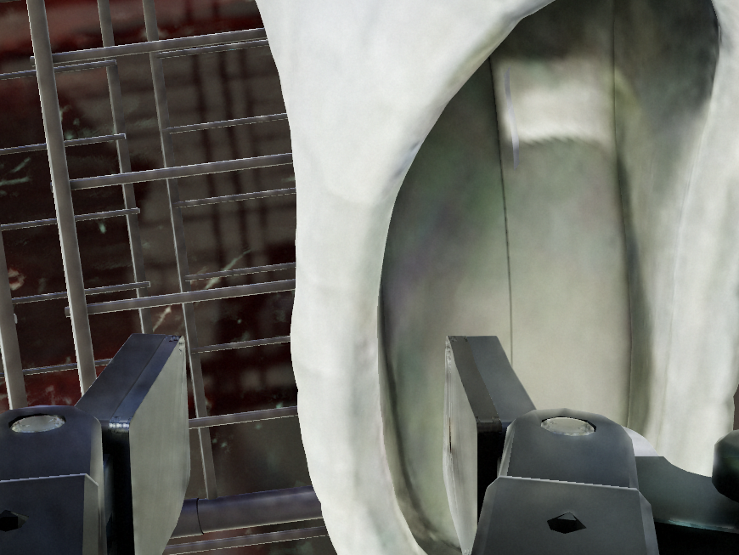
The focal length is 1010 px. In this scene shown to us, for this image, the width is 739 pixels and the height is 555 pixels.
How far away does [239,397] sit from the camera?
556 mm

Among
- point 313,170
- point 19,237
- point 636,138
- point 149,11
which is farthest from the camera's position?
point 19,237

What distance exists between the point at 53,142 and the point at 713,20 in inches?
5.76

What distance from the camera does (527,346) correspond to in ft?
0.708

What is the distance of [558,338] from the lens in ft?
0.708

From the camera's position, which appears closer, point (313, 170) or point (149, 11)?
point (313, 170)

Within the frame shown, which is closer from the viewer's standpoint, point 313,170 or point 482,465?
point 482,465

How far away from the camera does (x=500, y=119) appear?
0.699ft

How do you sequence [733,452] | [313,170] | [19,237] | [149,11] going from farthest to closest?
1. [19,237]
2. [149,11]
3. [313,170]
4. [733,452]

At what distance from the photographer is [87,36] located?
542 mm

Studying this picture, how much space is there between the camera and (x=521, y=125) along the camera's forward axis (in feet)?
0.698

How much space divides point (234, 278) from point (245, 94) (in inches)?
3.92

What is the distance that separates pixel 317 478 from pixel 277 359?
350 millimetres

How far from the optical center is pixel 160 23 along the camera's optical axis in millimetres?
543

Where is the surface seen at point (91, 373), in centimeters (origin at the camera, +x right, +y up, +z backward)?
(-6.6, -2.3, -24.0)

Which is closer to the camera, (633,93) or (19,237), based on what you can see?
(633,93)

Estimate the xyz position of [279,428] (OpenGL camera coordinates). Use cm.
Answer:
(-5.0, -8.3, -55.7)

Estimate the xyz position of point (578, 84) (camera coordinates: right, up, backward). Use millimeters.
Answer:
(44, 41, -215)

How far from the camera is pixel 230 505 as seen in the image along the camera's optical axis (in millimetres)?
412

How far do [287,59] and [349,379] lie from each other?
0.064m

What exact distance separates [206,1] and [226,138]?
74 millimetres

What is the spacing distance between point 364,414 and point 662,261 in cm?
6.7

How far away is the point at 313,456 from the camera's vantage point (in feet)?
0.675
